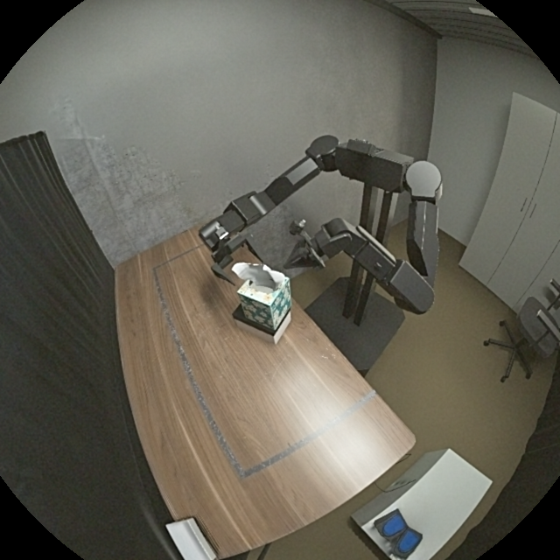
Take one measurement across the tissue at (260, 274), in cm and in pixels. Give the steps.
Physical span ≈ 13.3 cm
Opposite edges: (237, 264), (280, 284)
Span in the image = √((280 − 237)² + (284 − 264)²) = 47 px
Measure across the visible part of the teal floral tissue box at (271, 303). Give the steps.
Physical span ≈ 15.7 cm
Opposite edges: (242, 306), (291, 302)
Span in the image = √((291 − 242)² + (306 − 302)²) = 49 px
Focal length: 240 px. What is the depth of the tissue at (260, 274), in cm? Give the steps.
Distance from the camera = focal length × physical span / span in the image = 240 × 13.3 / 47 = 67.9 cm
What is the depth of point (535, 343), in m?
0.856
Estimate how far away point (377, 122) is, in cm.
156.4
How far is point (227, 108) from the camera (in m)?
1.016
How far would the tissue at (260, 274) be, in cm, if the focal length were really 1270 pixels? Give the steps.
Distance from the camera = focal length × physical span / span in the image = 1270 × 13.3 / 47 = 359.4 cm
